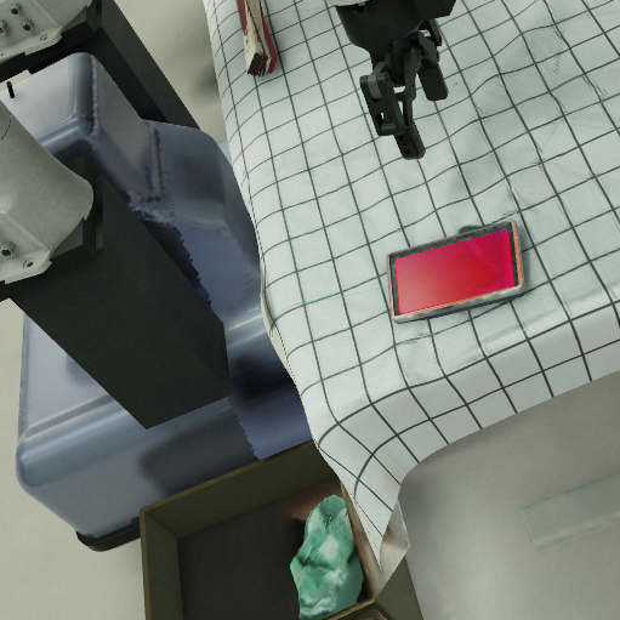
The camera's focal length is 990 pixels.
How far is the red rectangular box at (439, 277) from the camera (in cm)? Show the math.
Actual size ≈ 12.6 cm
Edge pixels: (388, 290), (521, 257)
Apparent size = sqrt((521 - 388)^2 + (290 - 257)^2) = 137 px
Distance = focal length * actual size / apparent size = 990 * 12.6 / 137 = 91.1 cm
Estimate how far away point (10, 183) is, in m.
1.109
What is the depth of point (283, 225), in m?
1.053
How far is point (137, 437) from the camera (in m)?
1.486
